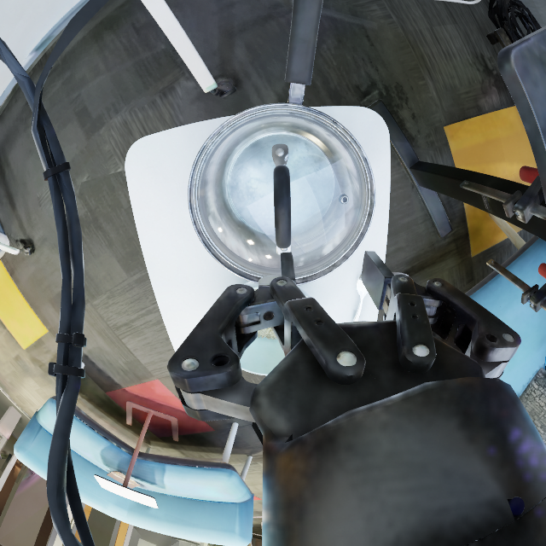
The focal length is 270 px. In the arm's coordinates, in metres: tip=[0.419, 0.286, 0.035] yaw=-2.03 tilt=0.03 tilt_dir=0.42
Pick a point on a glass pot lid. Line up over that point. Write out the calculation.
Glass pot lid: pixel (316, 217)
Spot straight below the gripper: (314, 230)
Gap right in the picture ≈ 0.002 m
Gap up in the picture ≈ 0.012 m
Picture right, in the arm's axes = (cos(yaw), sin(yaw)) = (cos(-2.03), sin(-2.03)) = (-0.443, -0.896)
Picture up, in the arm's axes = (-sin(yaw), cos(yaw)) = (0.896, -0.443)
Move = gap right * picture right + gap up * picture up = 0.002 * (-0.443, -0.896) + 0.012 * (0.896, -0.443) = (0.010, -0.007) m
New position = tip + move = (0.419, 0.286) + (0.010, -0.007) = (0.429, 0.279) m
Length of the move = sqrt(0.010^2 + (-0.007)^2) = 0.012 m
Lined up to begin with (within 0.02 m)? 0.012 < 0.02, so yes
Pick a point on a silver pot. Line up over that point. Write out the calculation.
Silver pot: pixel (296, 55)
Spot straight below the gripper: (314, 230)
Gap right in the picture ≈ -0.014 m
Gap up in the picture ≈ 0.156 m
Picture right, in the arm's axes = (cos(yaw), sin(yaw)) = (cos(-2.03), sin(-2.03)) = (-0.443, -0.896)
Picture up, in the arm's axes = (-sin(yaw), cos(yaw)) = (0.896, -0.443)
Move = gap right * picture right + gap up * picture up = -0.014 * (-0.443, -0.896) + 0.156 * (0.896, -0.443) = (0.146, -0.057) m
New position = tip + move = (0.419, 0.286) + (0.146, -0.057) = (0.565, 0.229) m
Length of the move = sqrt(0.146^2 + (-0.057)^2) = 0.157 m
Lined up to begin with (within 0.02 m)? 0.157 >= 0.02, so no
